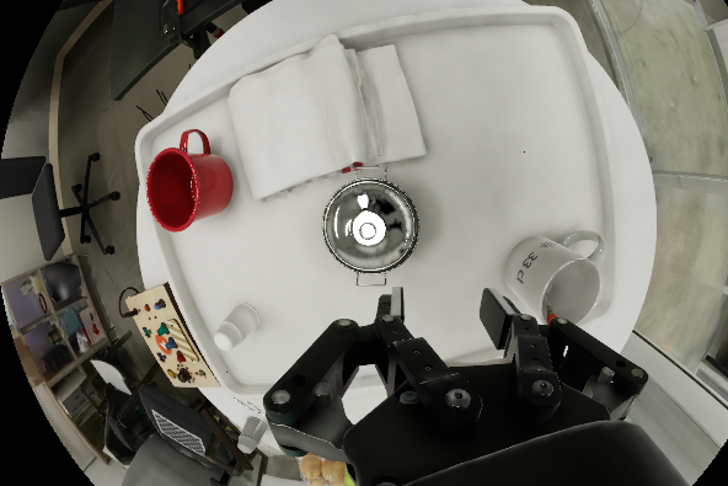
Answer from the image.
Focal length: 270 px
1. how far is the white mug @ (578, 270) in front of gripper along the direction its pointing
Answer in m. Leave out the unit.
0.099
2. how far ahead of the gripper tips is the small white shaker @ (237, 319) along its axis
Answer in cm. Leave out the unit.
11.6
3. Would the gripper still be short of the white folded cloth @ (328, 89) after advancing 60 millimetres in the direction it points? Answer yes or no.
Yes.
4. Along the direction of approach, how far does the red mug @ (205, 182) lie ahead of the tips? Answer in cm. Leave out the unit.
9.1
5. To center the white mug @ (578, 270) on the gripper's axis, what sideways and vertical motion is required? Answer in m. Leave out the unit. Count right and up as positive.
[0.183, -0.025]
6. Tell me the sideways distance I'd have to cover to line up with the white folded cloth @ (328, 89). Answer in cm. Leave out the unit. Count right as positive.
-9.6
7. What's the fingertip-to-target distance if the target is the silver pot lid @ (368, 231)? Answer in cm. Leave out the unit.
11.4
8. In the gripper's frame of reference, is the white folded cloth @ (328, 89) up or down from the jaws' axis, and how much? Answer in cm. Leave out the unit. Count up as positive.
16.4
